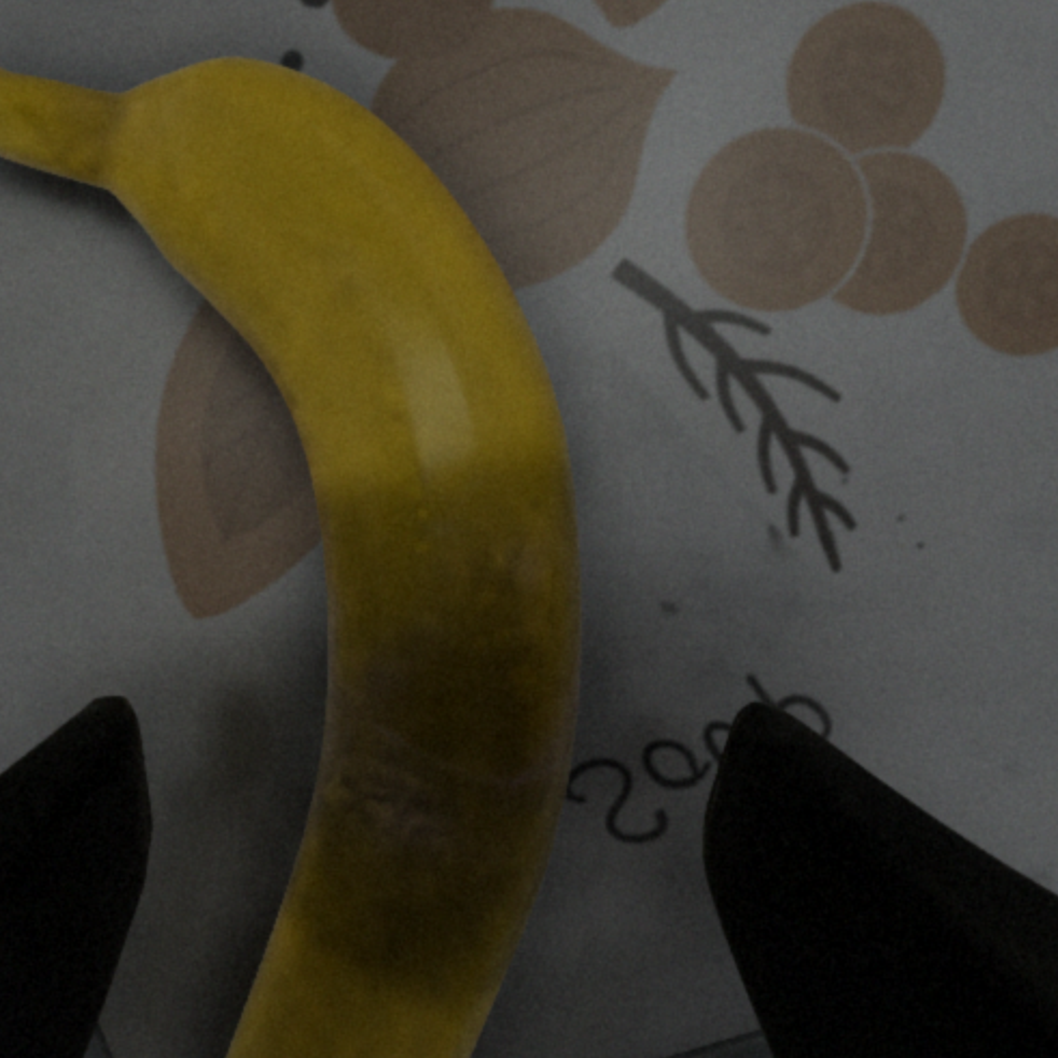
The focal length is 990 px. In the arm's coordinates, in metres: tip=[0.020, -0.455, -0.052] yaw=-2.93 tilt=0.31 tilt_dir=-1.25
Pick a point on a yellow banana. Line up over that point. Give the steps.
Yellow banana: at (220, 160)
Where the gripper would land: (438, 704)
Offset right in the image ≈ -0.025 m
Offset up in the image ≈ 0.073 m
Image right, in the arm's axes = (cos(yaw), sin(yaw)) = (cos(-2.93), sin(-2.93)) = (-0.978, -0.210)
Image up, in the arm's axes = (-sin(yaw), cos(yaw)) = (0.210, -0.978)
Move = offset right × image right + offset up × image up = -0.025 × (-0.978, -0.210) + 0.073 × (0.210, -0.978) = (0.040, -0.066) m
Target = tip + move = (0.020, -0.455) + (0.040, -0.066) = (0.060, -0.521) m
Distance to move = √(0.040² + (-0.066)²) = 0.077 m
Lined up before moving (within 0.02 m)? 0.077 ≥ 0.02, so no
